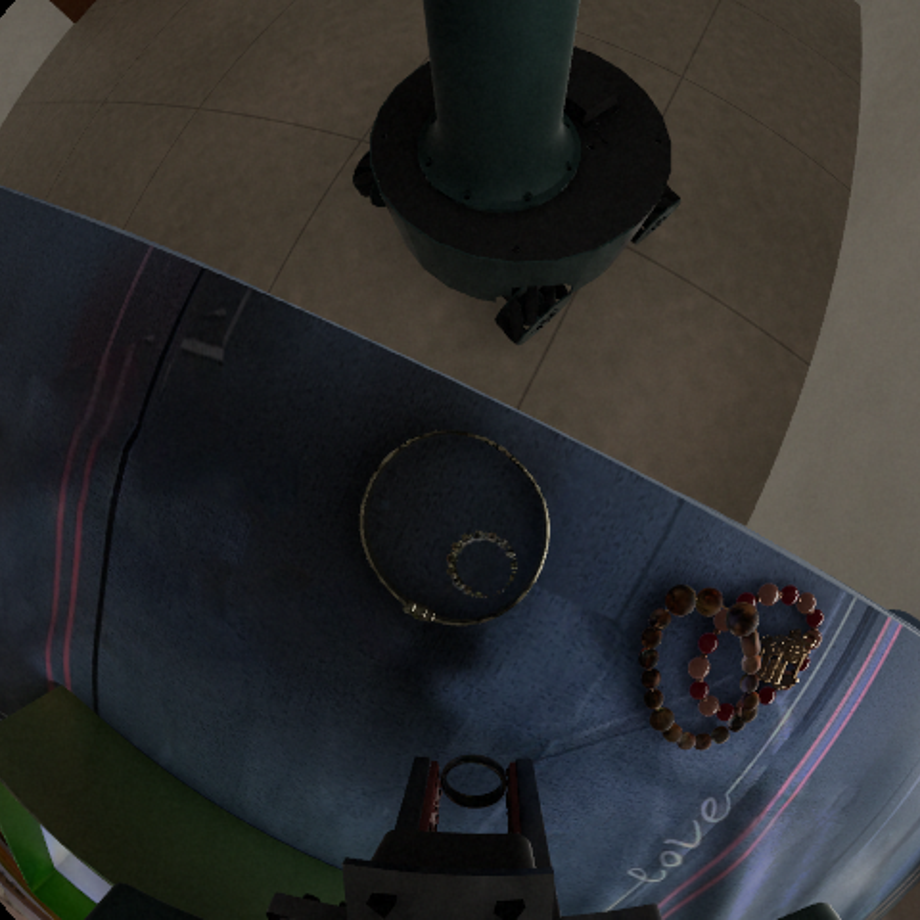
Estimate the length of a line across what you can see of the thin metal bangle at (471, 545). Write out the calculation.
True size ≈ 6.0 cm
Endpoints: (385, 459), (522, 596)
Size in the image = sqrt((522 - 385)^2 + (596 - 459)^2) = 194 px
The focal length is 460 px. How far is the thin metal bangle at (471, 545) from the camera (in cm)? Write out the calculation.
Depth = focal length * true size / size in the image = 460 * 6.0 / 194 = 14.2 cm
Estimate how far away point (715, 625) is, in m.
0.14
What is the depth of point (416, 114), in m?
0.58
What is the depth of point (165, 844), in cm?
11.2
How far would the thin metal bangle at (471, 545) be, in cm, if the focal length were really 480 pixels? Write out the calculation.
Depth = focal length * true size / size in the image = 480 * 6.0 / 194 = 14.8 cm
